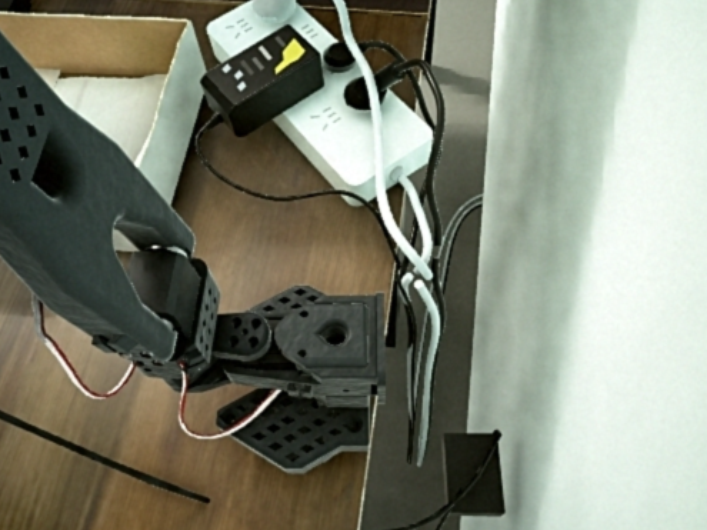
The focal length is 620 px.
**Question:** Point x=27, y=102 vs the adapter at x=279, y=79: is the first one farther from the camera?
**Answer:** Nope.

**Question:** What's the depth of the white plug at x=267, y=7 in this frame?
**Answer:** 487 millimetres.

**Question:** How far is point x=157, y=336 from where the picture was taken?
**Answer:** 245 millimetres.

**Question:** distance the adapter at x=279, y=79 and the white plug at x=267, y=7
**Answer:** 90 millimetres.

